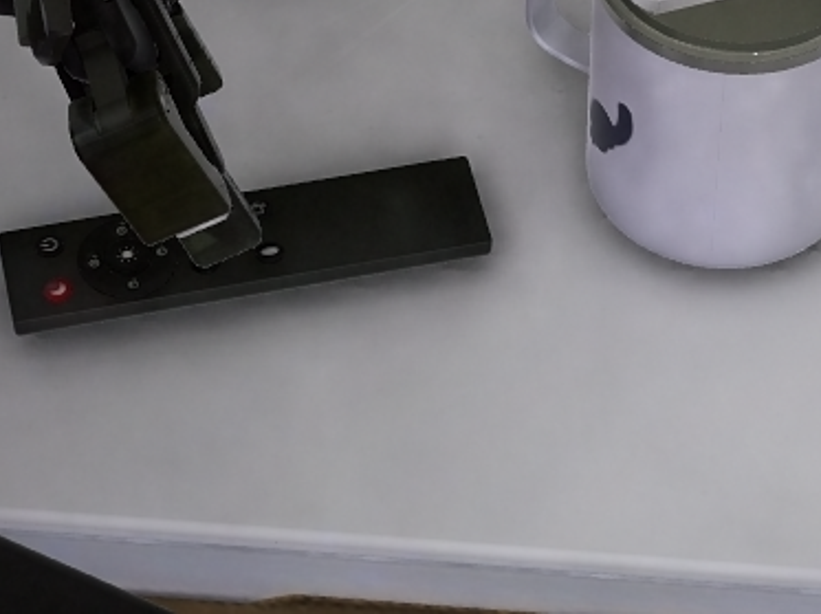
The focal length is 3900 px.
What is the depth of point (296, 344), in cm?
121.5
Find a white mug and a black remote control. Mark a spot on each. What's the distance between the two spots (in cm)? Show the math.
White mug: at (771, 196), depth ~ 121.7 cm
Black remote control: at (78, 278), depth ~ 121.1 cm
Gap across the image ~ 21.7 cm
Depth gap = 121.7 - 121.1 = 0.6 cm
Distance = sqrt(gap across the image**2 + depth gap**2) = sqrt(21.7**2 + 0.6**2) = 21.7 cm
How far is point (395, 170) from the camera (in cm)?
124.9
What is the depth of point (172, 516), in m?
1.166
